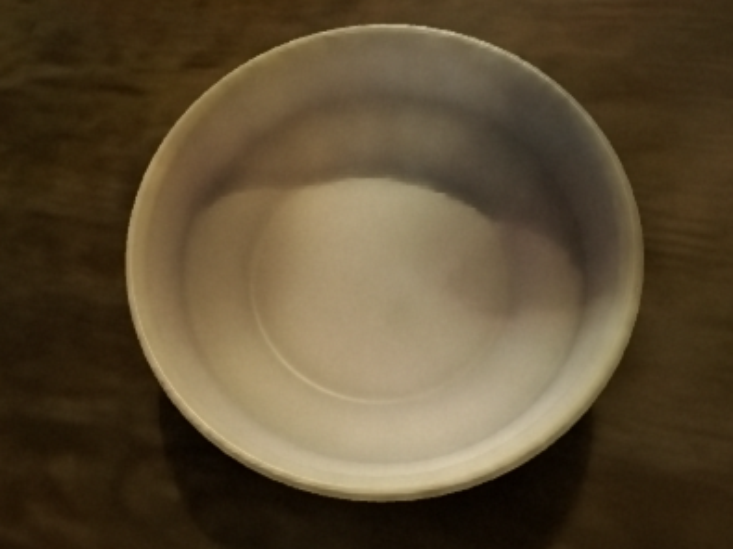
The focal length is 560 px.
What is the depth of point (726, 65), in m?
0.123
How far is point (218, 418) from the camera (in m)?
0.098
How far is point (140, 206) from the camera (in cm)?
11.2
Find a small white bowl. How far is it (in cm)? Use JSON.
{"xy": [474, 201], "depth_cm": 12.2}
